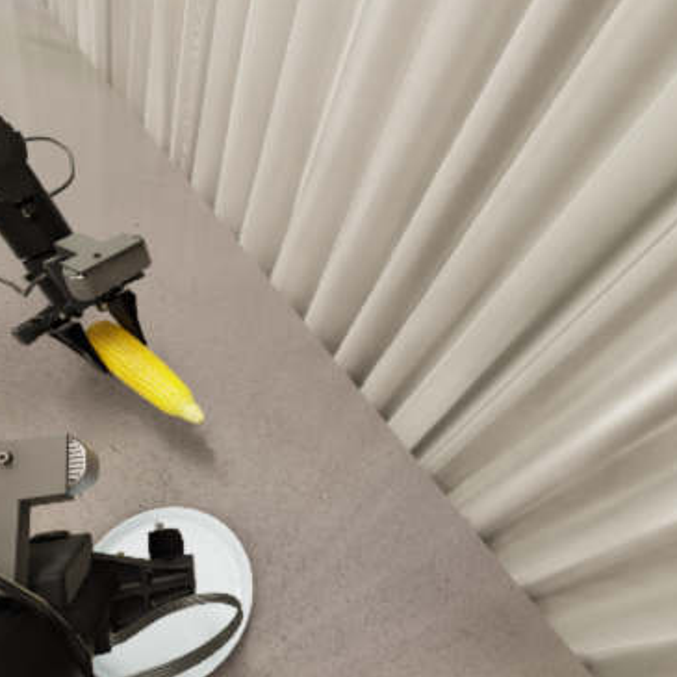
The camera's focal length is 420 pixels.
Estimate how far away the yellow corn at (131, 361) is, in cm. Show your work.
Actual size ≈ 16.4 cm
Endpoints: (89, 326), (202, 420)
Size in the image = √((202 - 89)² + (420 - 326)²) = 147 px
Depth = focal length · actual size / size in the image = 420 · 16.4 / 147 = 46.9 cm
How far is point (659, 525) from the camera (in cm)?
43.1
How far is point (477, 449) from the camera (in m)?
0.609
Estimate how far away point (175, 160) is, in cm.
109.0
